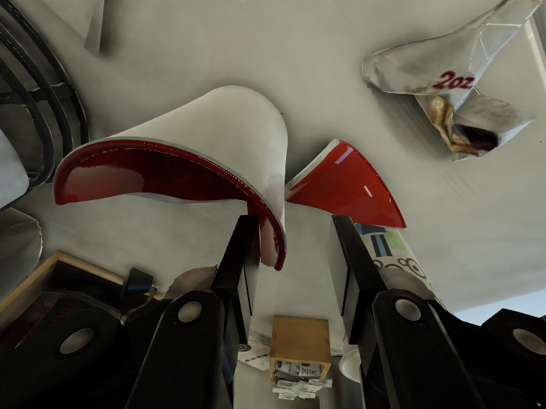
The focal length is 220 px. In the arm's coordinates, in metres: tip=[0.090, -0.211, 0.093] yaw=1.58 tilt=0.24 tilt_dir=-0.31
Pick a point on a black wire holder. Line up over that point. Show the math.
Black wire holder: at (22, 95)
Going straight down, the gripper lands at: (299, 135)
Offset right in the picture ≈ -0.170 m
Offset up in the picture ≈ 0.034 m
Picture right, in the arm's axes = (cos(yaw), sin(yaw)) = (cos(1.58), sin(1.58)) = (-0.009, 1.000)
Picture up, in the arm's axes = (-sin(yaw), cos(yaw)) = (-1.000, -0.009)
Move = offset right · picture right + offset up · picture up = -0.170 · (-0.009, 1.000) + 0.034 · (-1.000, -0.009) = (-0.032, -0.170) m
New position = tip + move = (0.090, -0.211) + (-0.032, -0.170) = (0.058, -0.381) m
Length of the move = √((-0.032)² + (-0.170)²) = 0.173 m
Lined up before the move (within 0.02 m)? 0.173 ≥ 0.02, so no
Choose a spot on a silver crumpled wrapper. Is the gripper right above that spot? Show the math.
Silver crumpled wrapper: at (445, 76)
Going straight down, the gripper lands at: (299, 135)
Offset right in the picture ≈ 0.071 m
Offset up in the picture ≈ 0.047 m
Picture right, in the arm's axes = (cos(yaw), sin(yaw)) = (cos(1.58), sin(1.58)) = (-0.009, 1.000)
Picture up, in the arm's axes = (-sin(yaw), cos(yaw)) = (-1.000, -0.009)
Move = offset right · picture right + offset up · picture up = 0.071 · (-0.009, 1.000) + 0.047 · (-1.000, -0.009) = (-0.048, 0.071) m
New position = tip + move = (0.090, -0.211) + (-0.048, 0.071) = (0.042, -0.140) m
Length of the move = √((-0.048)² + 0.071²) = 0.086 m
Lined up (within 0.02 m)? 0.086 ≥ 0.02, so no
